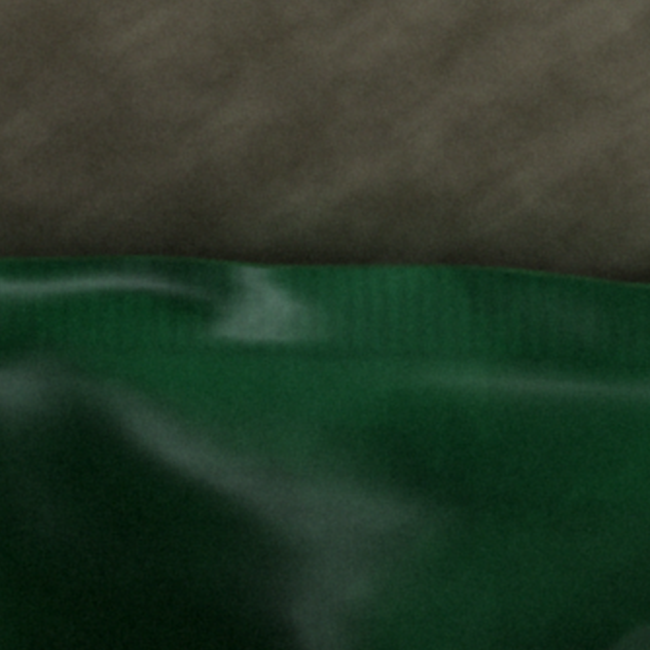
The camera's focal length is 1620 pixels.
distance camera pixel (113, 345)
(Unit: inches) Just the number. 4.4
What's the depth to pixel (520, 450), in inches? Just the number. 4.4
Any idea how far pixel (113, 345) is from pixel (63, 298), in inches? Just the number. 0.2
Compute the norm of the vector from pixel (183, 201) to pixel (80, 641). (Unit: inches) Just the number. 1.4
